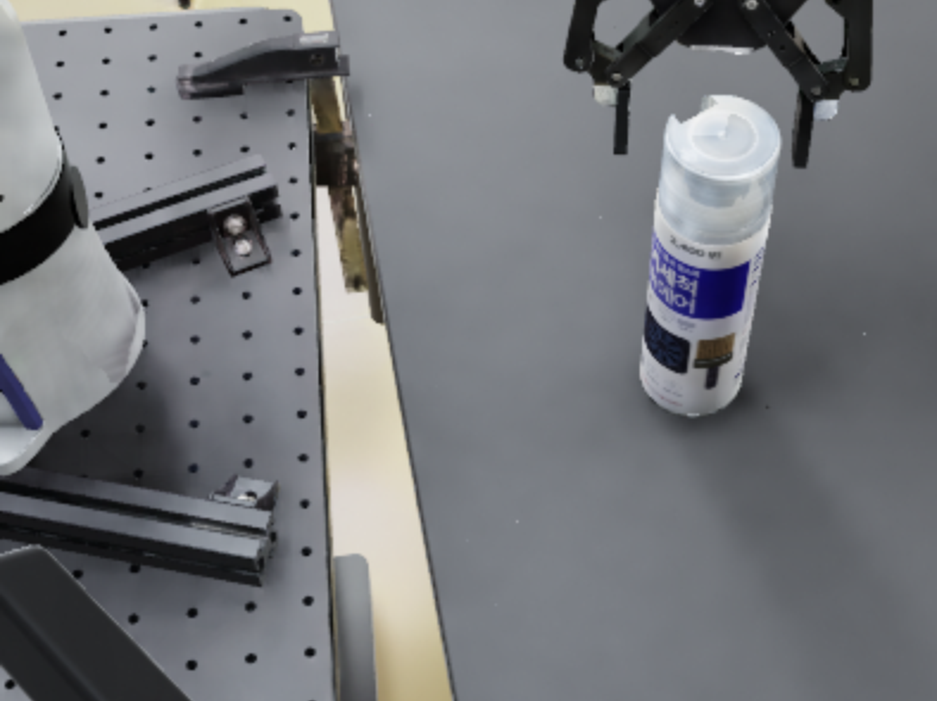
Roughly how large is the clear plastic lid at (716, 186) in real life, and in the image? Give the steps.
Physical size ≈ 7.6 cm
Opposite edges: (710, 244), (727, 95)
Size in pixels = √((727 - 710)² + (244 - 95)²) = 150 px
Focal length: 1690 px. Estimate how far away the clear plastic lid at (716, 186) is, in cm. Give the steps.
Depth = focal length × physical size / size in pixels = 1690 × 7.6 / 150 = 85.6 cm
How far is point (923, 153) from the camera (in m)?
1.13
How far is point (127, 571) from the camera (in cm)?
89.5
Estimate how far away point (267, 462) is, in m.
0.94
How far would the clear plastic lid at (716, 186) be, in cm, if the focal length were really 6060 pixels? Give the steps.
Depth = focal length × physical size / size in pixels = 6060 × 7.6 / 150 = 307.0 cm
